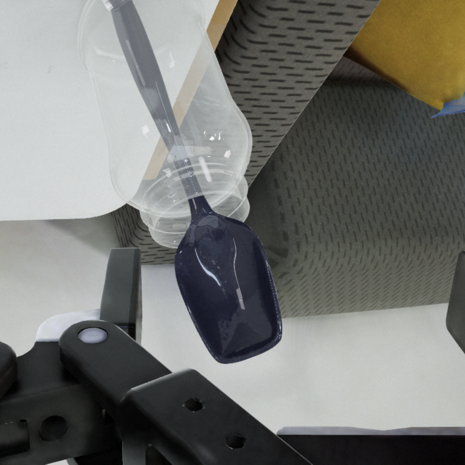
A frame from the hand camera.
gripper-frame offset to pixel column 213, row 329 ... 0 centimeters left, then 13 centimeters down, then 18 centimeters forward
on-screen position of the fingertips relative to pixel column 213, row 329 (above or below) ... above
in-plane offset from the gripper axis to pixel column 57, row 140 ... 12 centimeters left, then 8 centimeters down
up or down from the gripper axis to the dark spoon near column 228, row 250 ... down
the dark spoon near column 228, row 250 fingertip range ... 23 centimeters
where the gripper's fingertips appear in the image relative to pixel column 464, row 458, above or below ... above
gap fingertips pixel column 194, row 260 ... 23 centimeters
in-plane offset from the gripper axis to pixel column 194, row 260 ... 1 centimeter left, then 10 centimeters down
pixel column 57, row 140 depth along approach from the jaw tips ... 39 centimeters
